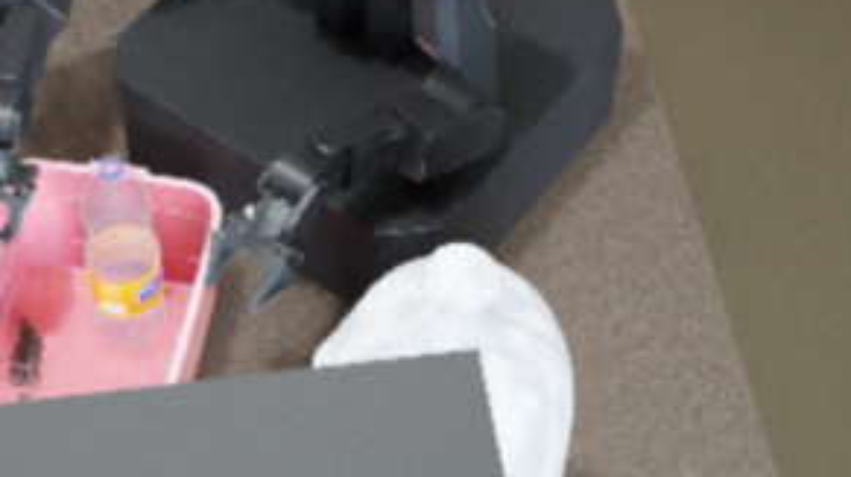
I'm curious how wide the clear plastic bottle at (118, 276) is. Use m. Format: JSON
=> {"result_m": 0.11}
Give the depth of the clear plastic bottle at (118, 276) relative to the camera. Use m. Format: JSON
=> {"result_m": 2.90}
